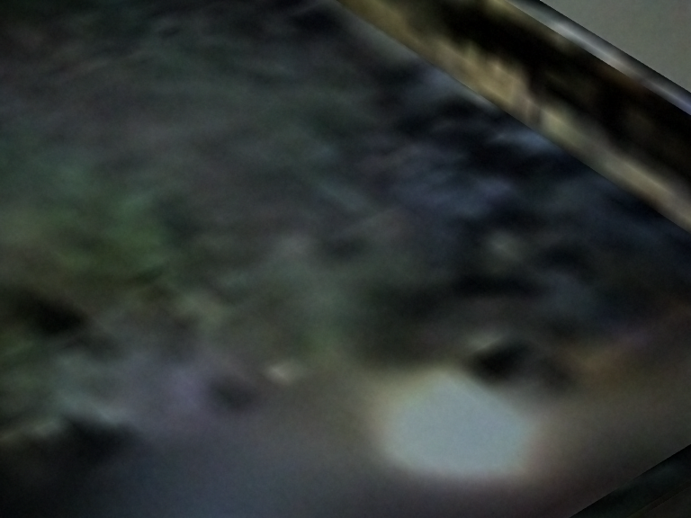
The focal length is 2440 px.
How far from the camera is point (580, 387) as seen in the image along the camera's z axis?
1.672 feet

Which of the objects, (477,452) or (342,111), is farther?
(342,111)

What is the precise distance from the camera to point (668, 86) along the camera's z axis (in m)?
0.549

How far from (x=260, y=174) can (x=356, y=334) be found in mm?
61

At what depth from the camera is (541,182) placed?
1.858 ft

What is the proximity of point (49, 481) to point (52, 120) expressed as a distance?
0.125 meters

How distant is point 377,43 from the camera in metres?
0.611

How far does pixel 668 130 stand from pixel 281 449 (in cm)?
12.2

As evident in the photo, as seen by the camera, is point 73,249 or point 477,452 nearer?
point 477,452

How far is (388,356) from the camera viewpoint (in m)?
0.516

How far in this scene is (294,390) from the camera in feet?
1.664

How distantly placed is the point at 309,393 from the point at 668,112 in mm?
108

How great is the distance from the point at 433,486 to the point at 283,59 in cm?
15.6

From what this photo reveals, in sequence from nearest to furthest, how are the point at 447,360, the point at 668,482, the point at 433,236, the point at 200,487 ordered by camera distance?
the point at 668,482
the point at 200,487
the point at 447,360
the point at 433,236

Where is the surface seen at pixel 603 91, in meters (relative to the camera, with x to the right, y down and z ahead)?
(0.059, -0.039, 0.560)

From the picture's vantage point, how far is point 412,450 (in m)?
0.493

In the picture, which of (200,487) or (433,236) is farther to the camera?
(433,236)

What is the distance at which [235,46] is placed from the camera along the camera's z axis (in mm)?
609

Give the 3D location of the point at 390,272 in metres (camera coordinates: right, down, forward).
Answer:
(0.010, 0.003, 0.539)

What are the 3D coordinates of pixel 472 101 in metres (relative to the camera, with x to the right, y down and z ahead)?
(0.031, -0.038, 0.592)

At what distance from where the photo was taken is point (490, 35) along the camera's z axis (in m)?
0.585

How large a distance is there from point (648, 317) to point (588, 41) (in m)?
0.073

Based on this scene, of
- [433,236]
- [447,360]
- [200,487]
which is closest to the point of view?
[200,487]
